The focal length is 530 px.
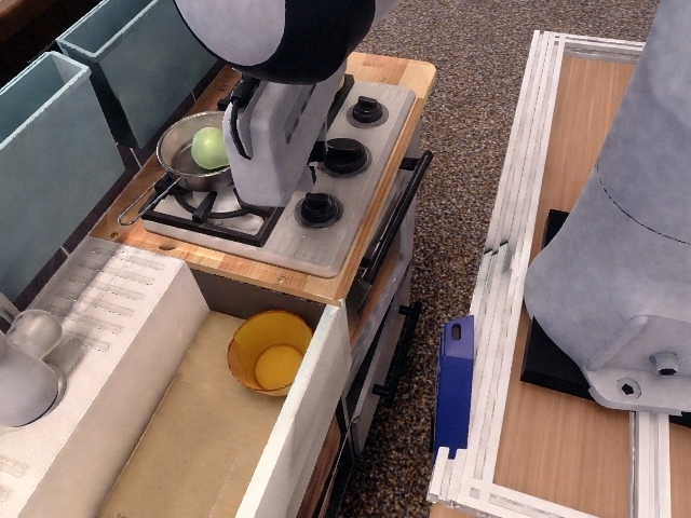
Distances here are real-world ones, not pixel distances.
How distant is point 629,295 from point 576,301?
46 millimetres

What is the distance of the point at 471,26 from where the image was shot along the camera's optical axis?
172.3 centimetres

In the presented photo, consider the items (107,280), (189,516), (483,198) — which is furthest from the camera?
(483,198)

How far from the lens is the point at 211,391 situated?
20.87 inches

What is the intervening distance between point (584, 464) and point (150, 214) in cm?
43.9

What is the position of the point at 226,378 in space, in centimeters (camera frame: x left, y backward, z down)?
(12.2, -53.7, 12.2)

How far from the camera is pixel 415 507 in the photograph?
0.855 m

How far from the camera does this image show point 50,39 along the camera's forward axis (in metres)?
0.612

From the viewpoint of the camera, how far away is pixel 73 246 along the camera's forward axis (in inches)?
20.71

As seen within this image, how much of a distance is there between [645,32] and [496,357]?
5.459 feet

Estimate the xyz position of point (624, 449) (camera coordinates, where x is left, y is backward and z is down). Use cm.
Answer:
(-20.3, -38.4, 13.9)

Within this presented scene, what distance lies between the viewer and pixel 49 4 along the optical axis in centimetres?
58.3

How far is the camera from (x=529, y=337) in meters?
0.416

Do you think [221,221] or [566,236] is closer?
[566,236]

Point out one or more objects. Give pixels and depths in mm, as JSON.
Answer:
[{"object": "silver pot", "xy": [180, 165], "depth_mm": 549}, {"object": "stove knob", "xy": [320, 209], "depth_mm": 508}, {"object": "tap", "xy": [24, 322], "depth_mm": 409}, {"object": "oven door", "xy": [390, 337], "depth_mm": 896}]

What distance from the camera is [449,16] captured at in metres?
1.768

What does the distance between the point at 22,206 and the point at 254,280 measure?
0.647 feet

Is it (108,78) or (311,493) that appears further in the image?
(311,493)
